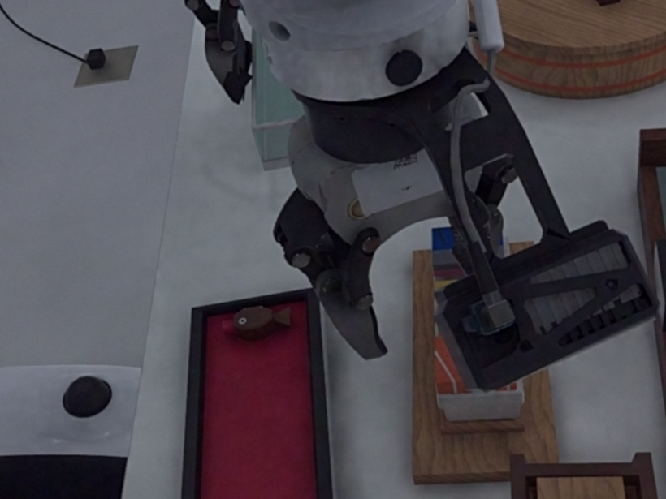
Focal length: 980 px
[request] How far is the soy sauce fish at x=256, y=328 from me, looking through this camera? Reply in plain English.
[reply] From the lens, the soy sauce fish at x=256, y=328 is about 22.1 inches away.
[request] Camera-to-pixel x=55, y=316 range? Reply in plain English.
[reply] The camera depth at pixel x=55, y=316 is 63.3 inches.
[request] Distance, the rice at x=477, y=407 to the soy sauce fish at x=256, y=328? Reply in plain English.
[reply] Measured in 3D, the distance from the rice at x=477, y=407 to the soy sauce fish at x=256, y=328 is 5.5 inches.
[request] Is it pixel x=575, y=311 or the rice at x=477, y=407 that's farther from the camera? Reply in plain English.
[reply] In terms of distance to the camera, between pixel x=575, y=311 and the rice at x=477, y=407 the larger belongs to the rice at x=477, y=407.
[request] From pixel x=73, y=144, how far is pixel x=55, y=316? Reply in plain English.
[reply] The 3D distance between pixel x=73, y=144 and pixel x=55, y=316 comes to 18.0 inches.
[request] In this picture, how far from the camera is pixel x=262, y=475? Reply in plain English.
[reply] Pixel x=262, y=475 lies at roughly 20.0 inches from the camera.
